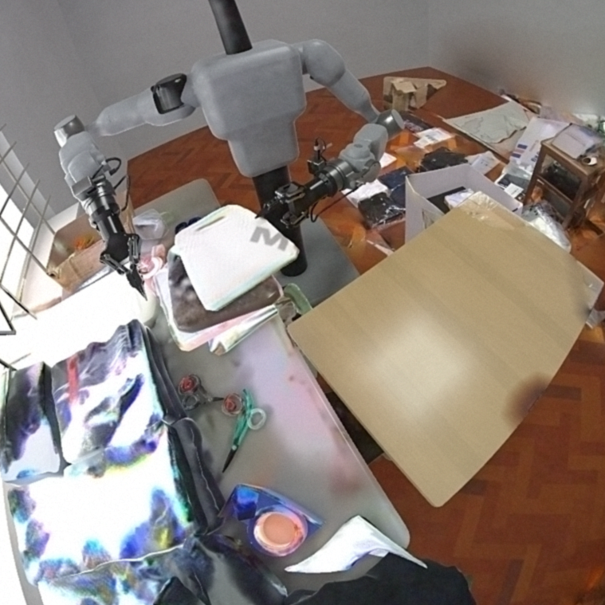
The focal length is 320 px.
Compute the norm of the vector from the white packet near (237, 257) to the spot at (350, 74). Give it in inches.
about 26.1 inches
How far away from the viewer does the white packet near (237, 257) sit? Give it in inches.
about 23.5 inches
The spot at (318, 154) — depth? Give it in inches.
about 28.2 inches
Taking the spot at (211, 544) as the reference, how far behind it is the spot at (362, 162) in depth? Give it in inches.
about 11.4 inches
